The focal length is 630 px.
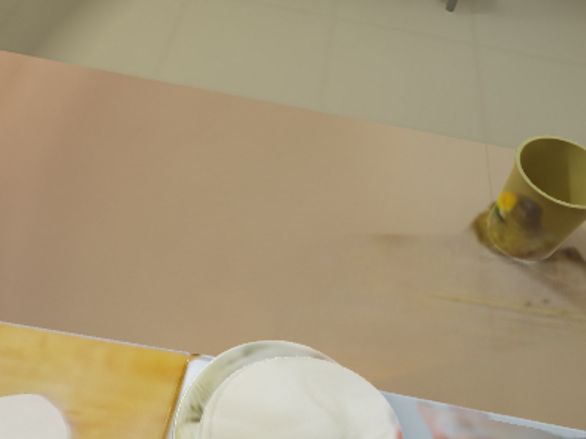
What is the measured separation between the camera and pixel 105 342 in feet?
2.381

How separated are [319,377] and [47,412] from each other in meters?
0.293

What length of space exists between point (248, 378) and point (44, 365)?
0.758ft

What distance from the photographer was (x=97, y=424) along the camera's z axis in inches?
26.20

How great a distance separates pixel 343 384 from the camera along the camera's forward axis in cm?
69.5

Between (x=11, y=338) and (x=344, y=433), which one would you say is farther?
(x=11, y=338)

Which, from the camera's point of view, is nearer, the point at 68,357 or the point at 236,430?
the point at 236,430

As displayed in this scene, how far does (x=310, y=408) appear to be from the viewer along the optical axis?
671 millimetres

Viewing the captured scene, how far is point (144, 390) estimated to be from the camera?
697 mm

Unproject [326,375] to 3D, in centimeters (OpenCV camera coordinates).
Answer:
(3.7, 17.2, 69.8)

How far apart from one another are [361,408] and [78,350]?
32.4cm

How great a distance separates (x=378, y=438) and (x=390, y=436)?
1.3 cm

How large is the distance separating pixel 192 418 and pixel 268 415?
0.081 meters

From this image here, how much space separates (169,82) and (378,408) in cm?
178.0

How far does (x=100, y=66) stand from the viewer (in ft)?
7.346

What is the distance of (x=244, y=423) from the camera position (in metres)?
0.650

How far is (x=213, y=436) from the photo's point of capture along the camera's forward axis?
2.106 feet

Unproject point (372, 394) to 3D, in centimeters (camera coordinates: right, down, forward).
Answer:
(8.7, 19.1, 69.2)

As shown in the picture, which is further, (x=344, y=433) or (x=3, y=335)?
(x=3, y=335)

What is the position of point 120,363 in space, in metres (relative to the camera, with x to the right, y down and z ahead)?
(-0.196, 0.164, 0.713)

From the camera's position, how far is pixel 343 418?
670mm
